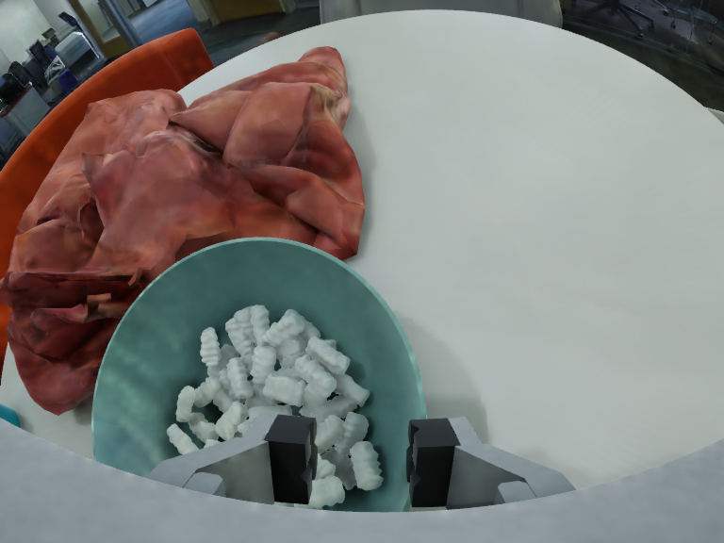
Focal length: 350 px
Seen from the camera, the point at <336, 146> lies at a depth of 241 millimeters.
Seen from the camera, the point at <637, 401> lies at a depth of 150 millimeters.
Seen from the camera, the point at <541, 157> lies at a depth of 241 millimeters.
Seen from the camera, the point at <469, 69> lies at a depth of 311 millimeters.
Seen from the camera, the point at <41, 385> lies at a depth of 176 millimeters.
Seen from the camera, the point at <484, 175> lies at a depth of 243 millimeters.
